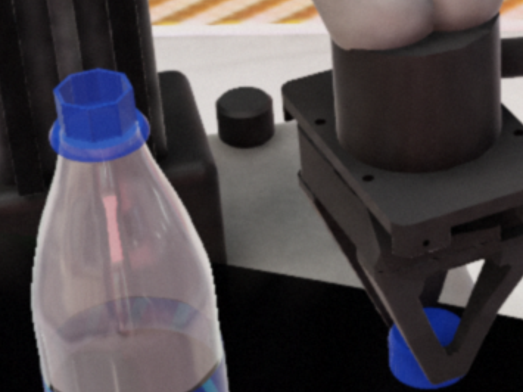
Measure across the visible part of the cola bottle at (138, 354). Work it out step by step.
Real size ≈ 6.2 cm
Edges: (41, 370), (223, 342)
Size in the image = √((223 - 41)² + (370 - 342)²) = 184 px
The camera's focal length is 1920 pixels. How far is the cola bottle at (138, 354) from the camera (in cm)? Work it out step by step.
Depth = focal length × real size / size in the image = 1920 × 6.2 / 184 = 64.7 cm
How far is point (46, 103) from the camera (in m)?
1.133
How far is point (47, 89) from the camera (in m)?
1.128
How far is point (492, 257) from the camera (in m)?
0.668
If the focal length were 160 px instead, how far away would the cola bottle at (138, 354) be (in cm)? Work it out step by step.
Depth = focal length × real size / size in the image = 160 × 6.2 / 184 = 5.4 cm
